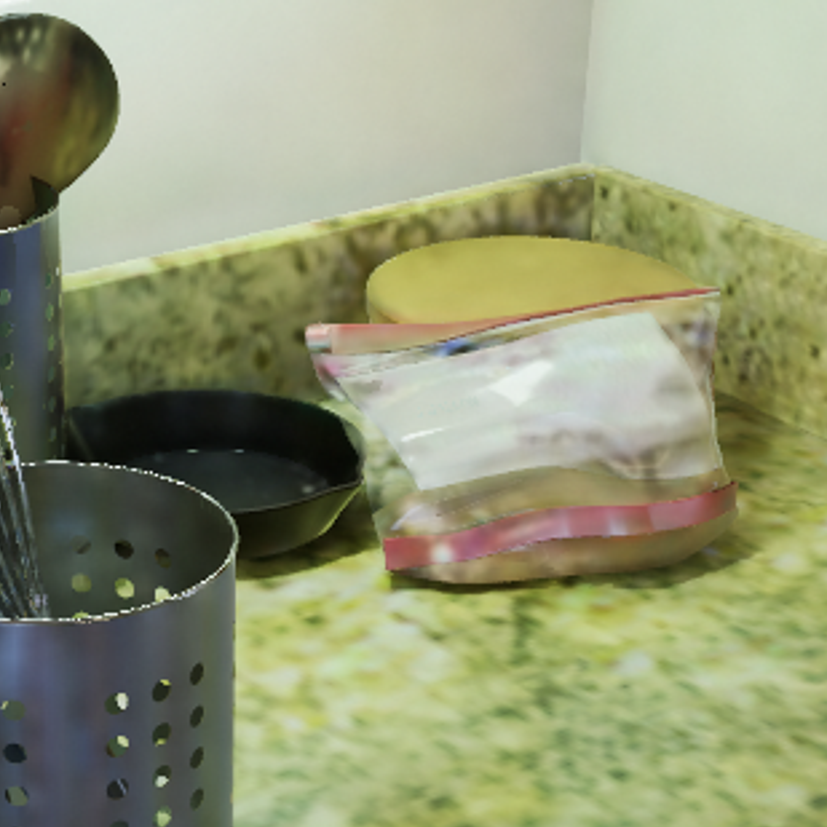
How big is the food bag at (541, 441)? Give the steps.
True size ~ 17.3 cm
Edge pixels: (359, 459), (714, 424)
Size in the image = sqrt((714 - 359)**2 + (459 - 424)**2) = 357 px
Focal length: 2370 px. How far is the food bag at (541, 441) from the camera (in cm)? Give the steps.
Depth = focal length * true size / size in the image = 2370 * 17.3 / 357 = 114.8 cm
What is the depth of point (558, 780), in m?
0.970
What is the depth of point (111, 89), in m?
1.099
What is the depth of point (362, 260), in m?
1.313
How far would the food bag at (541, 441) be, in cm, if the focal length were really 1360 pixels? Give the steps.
Depth = focal length * true size / size in the image = 1360 * 17.3 / 357 = 65.9 cm
